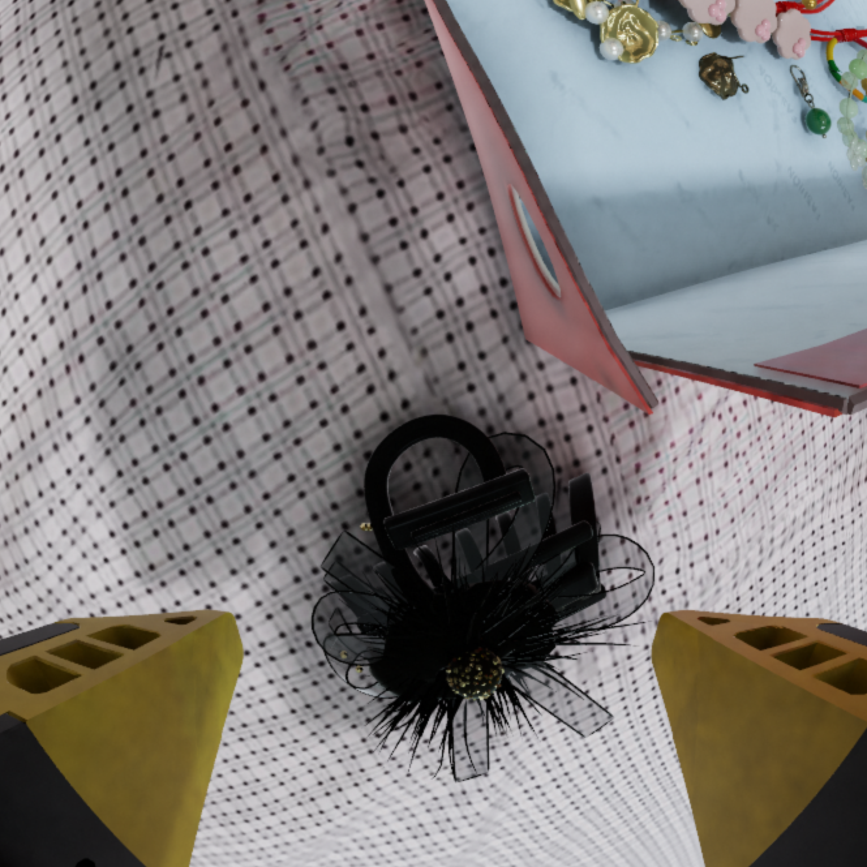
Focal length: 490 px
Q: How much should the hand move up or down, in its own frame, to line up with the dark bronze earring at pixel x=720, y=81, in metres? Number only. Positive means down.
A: -0.138
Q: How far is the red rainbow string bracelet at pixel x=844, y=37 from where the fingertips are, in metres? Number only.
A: 0.246
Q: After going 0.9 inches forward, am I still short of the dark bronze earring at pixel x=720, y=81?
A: Yes.
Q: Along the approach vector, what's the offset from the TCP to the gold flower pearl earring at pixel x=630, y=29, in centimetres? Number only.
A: 3.7
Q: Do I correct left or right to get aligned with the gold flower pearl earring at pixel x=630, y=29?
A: right
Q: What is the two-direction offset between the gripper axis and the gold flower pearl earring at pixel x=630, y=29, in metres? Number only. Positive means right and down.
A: (0.048, -0.144)
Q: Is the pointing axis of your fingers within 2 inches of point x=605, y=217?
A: No.
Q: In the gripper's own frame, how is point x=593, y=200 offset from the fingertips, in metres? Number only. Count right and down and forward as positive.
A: (0.037, -0.095, 0.042)
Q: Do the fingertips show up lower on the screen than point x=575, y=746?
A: No.
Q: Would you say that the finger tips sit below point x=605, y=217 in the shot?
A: Yes.
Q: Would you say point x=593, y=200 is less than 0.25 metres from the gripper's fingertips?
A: Yes.
